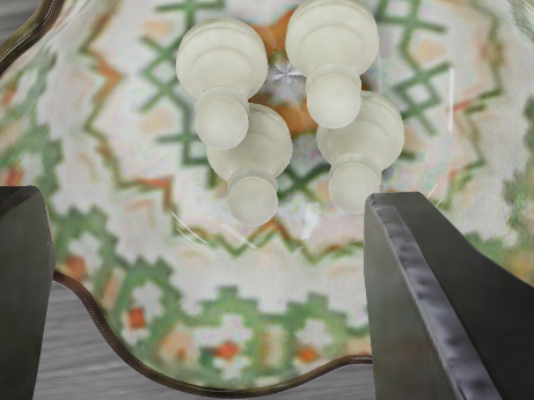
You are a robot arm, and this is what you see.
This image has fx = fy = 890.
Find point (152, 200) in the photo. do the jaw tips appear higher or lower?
Lower
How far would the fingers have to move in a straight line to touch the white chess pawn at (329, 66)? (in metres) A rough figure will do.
0.04 metres
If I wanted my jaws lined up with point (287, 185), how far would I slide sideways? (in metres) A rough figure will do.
Right: 0.01 metres
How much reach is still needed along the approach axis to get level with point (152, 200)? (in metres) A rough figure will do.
0.05 metres
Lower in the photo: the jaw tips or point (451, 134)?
The jaw tips
